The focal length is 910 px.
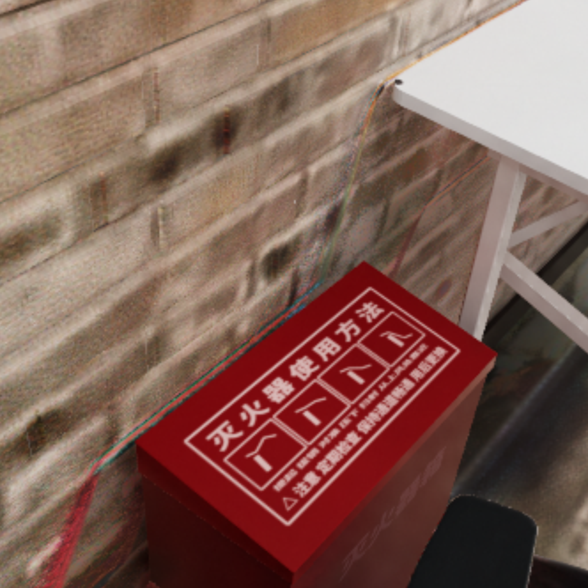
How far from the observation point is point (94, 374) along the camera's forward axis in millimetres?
750

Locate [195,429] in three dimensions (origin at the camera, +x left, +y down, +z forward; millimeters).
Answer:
(87, 121, 820)

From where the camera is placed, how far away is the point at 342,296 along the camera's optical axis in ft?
3.157

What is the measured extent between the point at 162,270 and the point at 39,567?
11.53 inches

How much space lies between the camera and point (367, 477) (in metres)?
0.812

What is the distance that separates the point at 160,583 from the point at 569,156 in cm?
58.9

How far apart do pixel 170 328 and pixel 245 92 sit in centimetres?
21.5

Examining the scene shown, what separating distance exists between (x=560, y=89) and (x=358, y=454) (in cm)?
42.4

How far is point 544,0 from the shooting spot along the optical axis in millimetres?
1070

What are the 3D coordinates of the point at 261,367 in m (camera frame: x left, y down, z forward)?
(0.031, 0.071, 0.880)

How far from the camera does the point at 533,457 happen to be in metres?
1.514

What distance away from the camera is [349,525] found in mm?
816

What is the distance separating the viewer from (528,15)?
1037 mm

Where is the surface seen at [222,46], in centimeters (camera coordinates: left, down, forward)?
(5.1, -18.1, 68.4)

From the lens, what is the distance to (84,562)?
0.880m

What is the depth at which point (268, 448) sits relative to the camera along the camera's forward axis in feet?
2.681

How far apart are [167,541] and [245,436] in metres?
0.140
